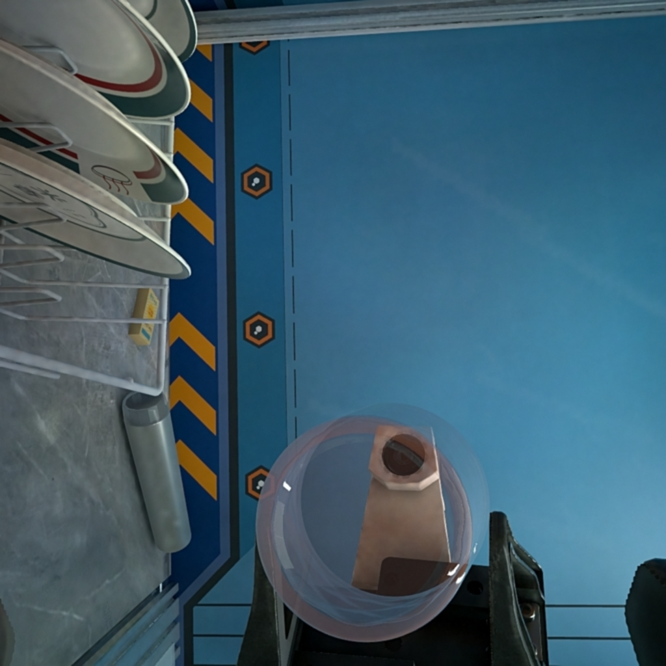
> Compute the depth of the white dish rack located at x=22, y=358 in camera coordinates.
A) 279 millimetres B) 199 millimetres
A
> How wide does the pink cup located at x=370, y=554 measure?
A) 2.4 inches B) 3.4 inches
A
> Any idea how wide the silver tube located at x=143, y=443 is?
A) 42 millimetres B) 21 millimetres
A
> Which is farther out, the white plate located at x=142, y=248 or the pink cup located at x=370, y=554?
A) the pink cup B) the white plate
B
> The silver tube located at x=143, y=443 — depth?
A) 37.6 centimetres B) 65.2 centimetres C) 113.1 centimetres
B
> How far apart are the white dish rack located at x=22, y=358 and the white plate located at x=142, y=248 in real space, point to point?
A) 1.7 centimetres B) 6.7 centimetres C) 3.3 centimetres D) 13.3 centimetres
D
